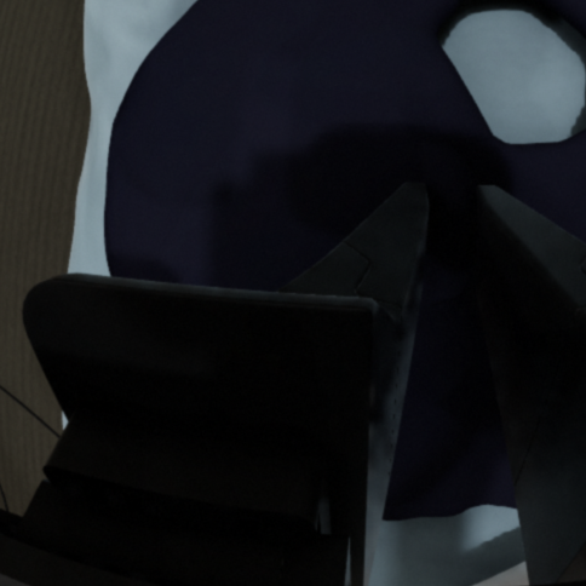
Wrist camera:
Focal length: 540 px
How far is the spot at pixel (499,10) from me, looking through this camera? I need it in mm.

140mm

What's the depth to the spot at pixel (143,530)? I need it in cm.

4.3cm

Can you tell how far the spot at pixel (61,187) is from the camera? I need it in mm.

1142mm

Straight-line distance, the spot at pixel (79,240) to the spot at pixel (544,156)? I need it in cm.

18.4cm

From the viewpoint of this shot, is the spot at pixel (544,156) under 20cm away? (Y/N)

Y

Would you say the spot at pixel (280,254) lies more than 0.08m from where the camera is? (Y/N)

Y

